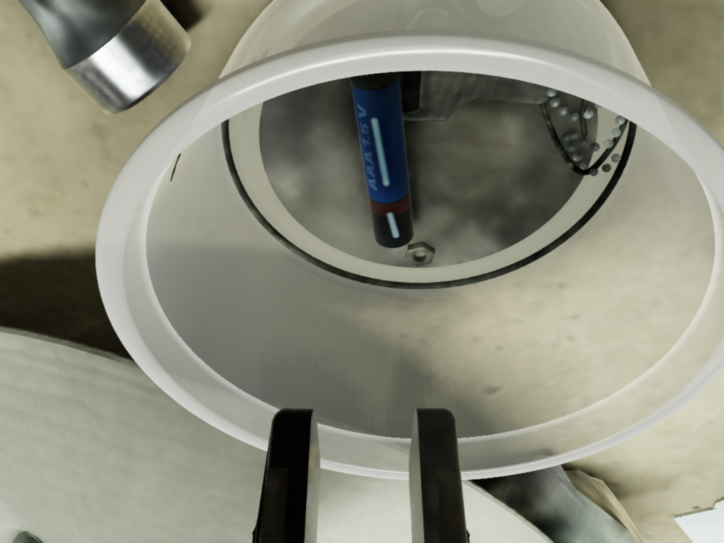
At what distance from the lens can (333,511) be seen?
0.628ft

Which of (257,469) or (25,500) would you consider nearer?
(257,469)

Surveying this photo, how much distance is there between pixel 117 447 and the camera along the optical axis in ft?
0.606

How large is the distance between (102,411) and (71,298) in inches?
1.99

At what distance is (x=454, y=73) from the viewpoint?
15.3cm

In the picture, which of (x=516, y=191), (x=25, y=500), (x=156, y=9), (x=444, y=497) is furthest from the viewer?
(x=25, y=500)

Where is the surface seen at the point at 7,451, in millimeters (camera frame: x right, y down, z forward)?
(-106, 54, 208)

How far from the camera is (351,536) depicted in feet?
0.663

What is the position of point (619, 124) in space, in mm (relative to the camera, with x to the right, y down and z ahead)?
(59, -34, 161)

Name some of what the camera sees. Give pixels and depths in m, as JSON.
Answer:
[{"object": "small battery", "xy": [384, 167], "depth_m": 0.161}, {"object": "steel nut", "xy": [421, 244], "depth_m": 0.190}]

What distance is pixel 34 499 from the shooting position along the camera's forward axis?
21.4 cm

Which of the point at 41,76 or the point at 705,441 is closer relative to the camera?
the point at 41,76

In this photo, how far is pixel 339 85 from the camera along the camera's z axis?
0.517 feet

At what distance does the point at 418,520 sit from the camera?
0.109 meters

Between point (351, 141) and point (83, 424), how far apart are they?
10.4cm

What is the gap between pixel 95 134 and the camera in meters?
0.172

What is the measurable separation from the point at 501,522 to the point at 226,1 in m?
0.152

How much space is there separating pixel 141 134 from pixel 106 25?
0.046 meters
